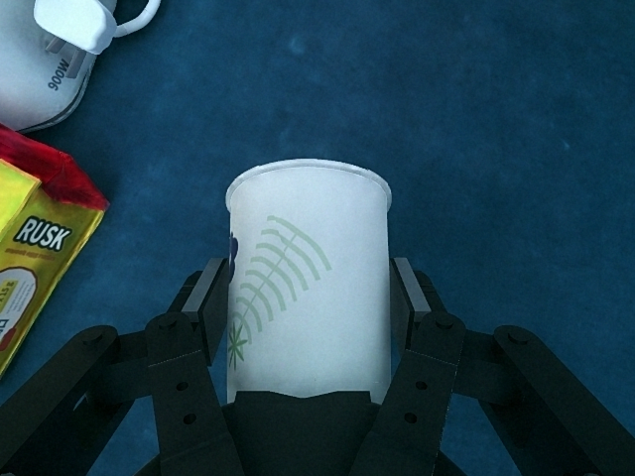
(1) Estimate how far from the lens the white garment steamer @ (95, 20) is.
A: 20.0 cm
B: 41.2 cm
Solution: A: 20.0 cm
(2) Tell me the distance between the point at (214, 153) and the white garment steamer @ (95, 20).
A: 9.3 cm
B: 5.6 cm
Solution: A: 9.3 cm
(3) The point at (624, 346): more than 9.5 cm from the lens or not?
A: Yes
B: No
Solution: A: Yes
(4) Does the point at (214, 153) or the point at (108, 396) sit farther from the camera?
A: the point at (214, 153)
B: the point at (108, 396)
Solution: A: the point at (214, 153)
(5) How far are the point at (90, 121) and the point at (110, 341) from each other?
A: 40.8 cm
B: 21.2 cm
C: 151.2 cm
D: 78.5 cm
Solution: B: 21.2 cm
